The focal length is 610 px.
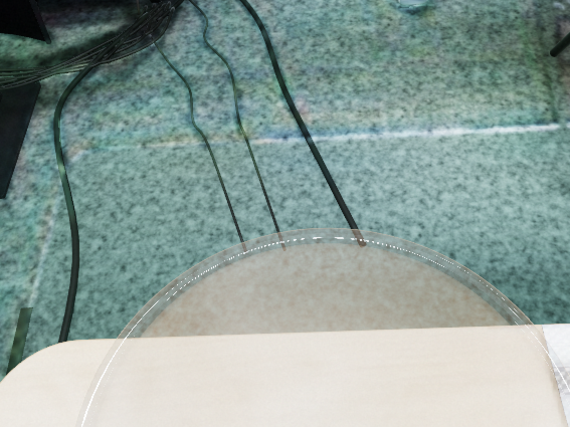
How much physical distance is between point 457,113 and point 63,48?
3.000 feet

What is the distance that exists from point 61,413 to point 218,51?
4.193 ft

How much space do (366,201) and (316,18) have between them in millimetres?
545

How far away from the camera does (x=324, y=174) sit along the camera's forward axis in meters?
1.163

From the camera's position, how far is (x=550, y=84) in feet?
4.170

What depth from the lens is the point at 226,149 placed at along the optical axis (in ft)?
4.039

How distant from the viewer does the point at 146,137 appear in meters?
1.266

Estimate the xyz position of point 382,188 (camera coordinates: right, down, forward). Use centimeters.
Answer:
(18.5, -4.7, 114.7)

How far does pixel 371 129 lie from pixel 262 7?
1.543 feet

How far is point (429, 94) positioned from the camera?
4.195 ft

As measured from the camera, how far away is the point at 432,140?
120.7cm

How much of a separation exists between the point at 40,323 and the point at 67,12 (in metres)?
0.851

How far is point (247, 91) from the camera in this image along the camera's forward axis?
1.322 metres

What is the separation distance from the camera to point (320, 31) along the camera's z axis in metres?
1.419

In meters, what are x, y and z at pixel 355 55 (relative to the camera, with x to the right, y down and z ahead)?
(0.158, -0.351, 1.364)

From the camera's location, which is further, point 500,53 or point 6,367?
point 500,53

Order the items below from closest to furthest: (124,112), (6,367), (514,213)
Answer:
(6,367)
(514,213)
(124,112)

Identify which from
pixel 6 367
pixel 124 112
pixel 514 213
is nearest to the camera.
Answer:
pixel 6 367

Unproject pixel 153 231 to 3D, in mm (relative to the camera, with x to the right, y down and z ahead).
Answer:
(-243, 34, 1127)

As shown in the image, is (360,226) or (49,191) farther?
(49,191)

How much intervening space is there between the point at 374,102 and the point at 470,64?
239 mm

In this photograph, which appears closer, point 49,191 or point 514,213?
point 514,213

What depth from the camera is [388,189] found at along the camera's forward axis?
1.145 metres
